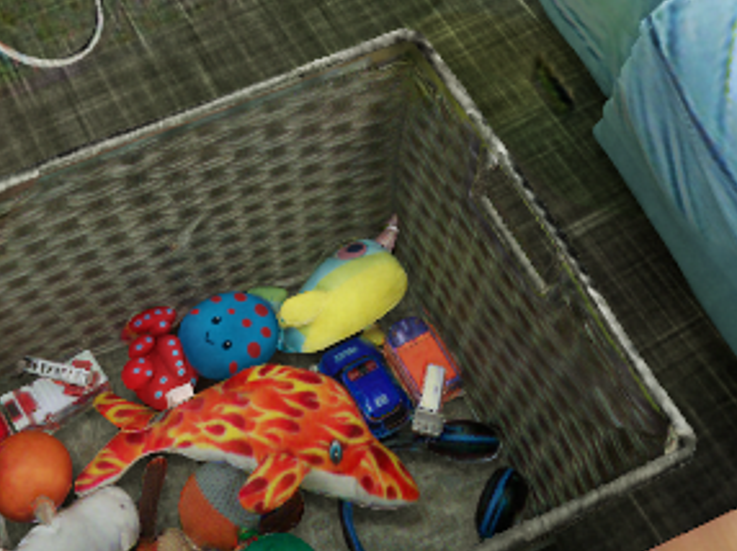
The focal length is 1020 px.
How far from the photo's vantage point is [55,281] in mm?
866

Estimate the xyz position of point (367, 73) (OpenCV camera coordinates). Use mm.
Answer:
(-1, -160, 798)

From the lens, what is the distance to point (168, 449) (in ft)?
3.091

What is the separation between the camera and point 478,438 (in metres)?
0.944

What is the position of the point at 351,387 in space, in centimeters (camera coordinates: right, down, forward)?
(-1.7, 10.0, 95.9)

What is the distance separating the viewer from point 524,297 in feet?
2.634

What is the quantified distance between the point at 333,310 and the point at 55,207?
297mm

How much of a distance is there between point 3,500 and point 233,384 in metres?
0.217

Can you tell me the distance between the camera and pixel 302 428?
2.968ft

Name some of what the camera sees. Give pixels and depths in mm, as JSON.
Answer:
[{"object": "headphones", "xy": [475, 438], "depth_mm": 943}, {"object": "orange toy vehicle", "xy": [423, 369], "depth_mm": 976}, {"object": "orange plush toy", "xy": [261, 402], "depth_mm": 911}, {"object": "round orange-grey toy", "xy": [207, 493], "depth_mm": 907}]

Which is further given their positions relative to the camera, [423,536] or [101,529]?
[423,536]

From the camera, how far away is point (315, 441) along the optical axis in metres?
0.903

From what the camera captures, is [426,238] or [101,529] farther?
[426,238]

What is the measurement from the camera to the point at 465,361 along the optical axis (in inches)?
38.71

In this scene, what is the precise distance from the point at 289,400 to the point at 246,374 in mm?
48

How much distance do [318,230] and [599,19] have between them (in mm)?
359

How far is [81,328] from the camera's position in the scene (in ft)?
3.129
